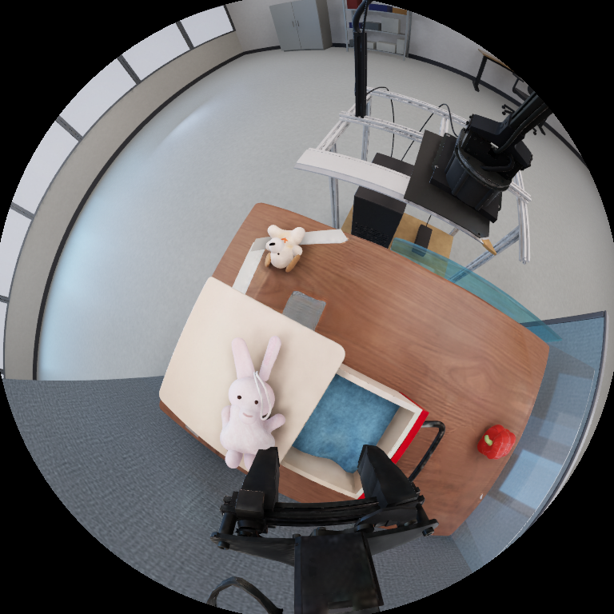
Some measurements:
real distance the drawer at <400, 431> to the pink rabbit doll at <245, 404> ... 0.144 metres.
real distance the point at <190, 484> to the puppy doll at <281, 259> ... 0.324 metres.
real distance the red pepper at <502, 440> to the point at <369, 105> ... 0.852 metres.
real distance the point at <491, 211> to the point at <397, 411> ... 0.345 metres.
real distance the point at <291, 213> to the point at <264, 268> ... 0.100 metres.
